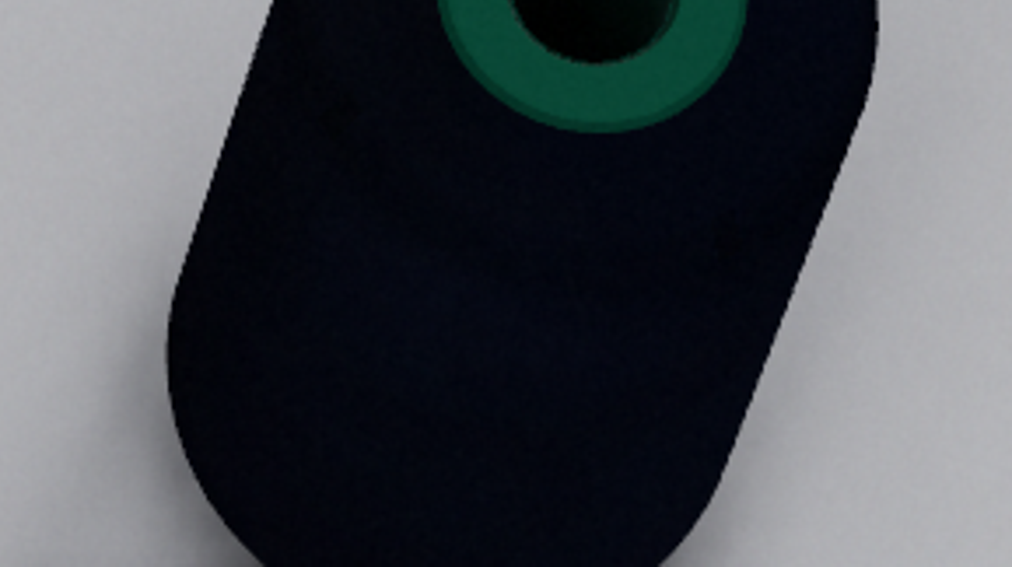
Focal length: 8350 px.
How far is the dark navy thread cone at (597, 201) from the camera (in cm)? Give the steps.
True size: about 5.6 cm
Edges: (245, 81), (801, 271)
Size in the image = sqrt((801 - 245)^2 + (271 - 81)^2) = 588 px
Distance = focal length * true size / size in the image = 8350 * 5.6 / 588 = 79.5 cm
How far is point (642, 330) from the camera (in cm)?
78.6
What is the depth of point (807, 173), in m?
0.778
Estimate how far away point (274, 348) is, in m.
0.822
